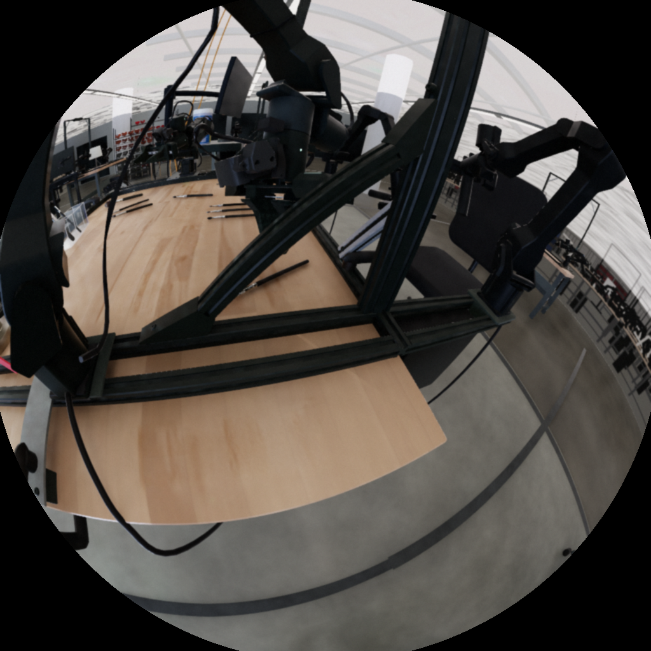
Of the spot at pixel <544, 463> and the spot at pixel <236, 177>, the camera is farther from the spot at pixel <544, 463>.
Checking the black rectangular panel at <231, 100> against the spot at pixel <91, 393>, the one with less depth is the spot at pixel <91, 393>.
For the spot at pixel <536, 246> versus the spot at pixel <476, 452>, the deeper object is the spot at pixel <476, 452>.
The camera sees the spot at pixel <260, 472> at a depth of 0.154 metres.
